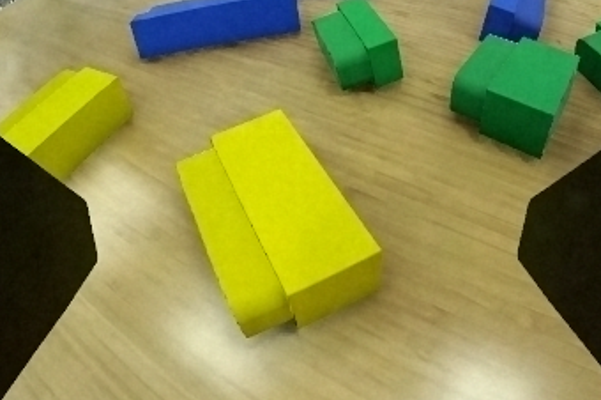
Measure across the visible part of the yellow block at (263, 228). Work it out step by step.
Actual size ≈ 5.8 cm
Opposite edges: (208, 256), (338, 191)
Size in pixels = √((338 − 208)² + (256 − 191)²) = 145 px
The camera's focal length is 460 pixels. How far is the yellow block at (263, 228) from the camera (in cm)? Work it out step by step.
Depth = focal length × actual size / size in pixels = 460 × 5.8 / 145 = 18.4 cm
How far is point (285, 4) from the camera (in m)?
0.33
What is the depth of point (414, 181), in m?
0.22
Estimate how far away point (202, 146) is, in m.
0.26
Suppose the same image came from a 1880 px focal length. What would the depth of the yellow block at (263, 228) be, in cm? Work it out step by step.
Depth = focal length × actual size / size in pixels = 1880 × 5.8 / 145 = 75.2 cm
